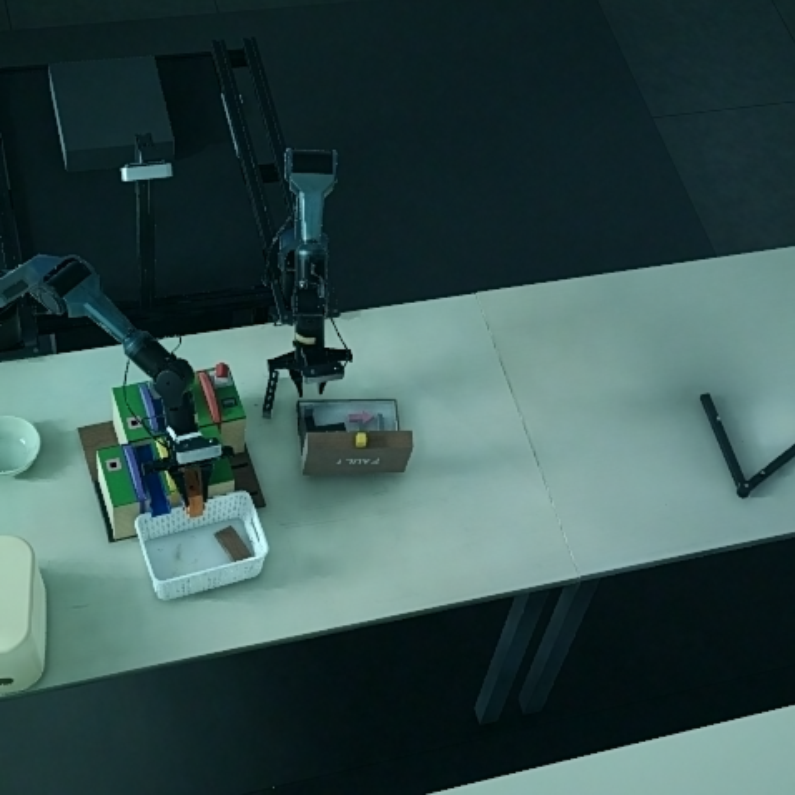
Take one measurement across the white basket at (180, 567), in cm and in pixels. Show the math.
Real size ≈ 22.0 cm
Opposite edges: (146, 559), (261, 528)
Size in the image = √((261 − 146)² + (559 − 528)²) = 119 px
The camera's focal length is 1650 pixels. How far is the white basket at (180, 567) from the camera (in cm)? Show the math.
Depth = focal length × real size ÷ size in the image = 1650 × 22.0 ÷ 119 = 305.0 cm
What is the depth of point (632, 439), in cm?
340.5
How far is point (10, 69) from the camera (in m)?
3.697
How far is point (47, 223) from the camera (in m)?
3.465
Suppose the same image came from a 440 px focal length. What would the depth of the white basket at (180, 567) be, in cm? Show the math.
Depth = focal length × real size ÷ size in the image = 440 × 22.0 ÷ 119 = 81.3 cm
